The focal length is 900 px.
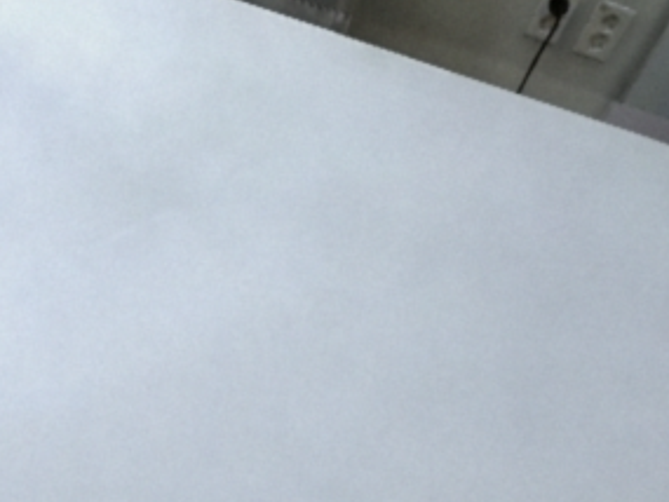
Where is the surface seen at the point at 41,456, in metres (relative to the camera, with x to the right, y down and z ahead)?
(-0.133, 0.093, 0.400)

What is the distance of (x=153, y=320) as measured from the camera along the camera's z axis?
0.472 metres

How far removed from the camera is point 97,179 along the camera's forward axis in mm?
528

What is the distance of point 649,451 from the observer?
1.698 feet

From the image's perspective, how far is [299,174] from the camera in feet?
1.924

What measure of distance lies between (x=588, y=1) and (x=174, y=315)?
1.561m

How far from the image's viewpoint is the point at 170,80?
60.9 centimetres

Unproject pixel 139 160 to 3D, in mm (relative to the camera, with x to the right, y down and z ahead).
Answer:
(-116, -53, 550)

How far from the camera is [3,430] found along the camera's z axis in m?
0.403

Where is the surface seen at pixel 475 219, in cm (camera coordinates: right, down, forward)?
(9.5, -2.0, 61.2)

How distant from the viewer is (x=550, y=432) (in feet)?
1.653

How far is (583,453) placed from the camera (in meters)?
0.501

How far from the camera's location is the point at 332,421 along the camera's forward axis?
463mm
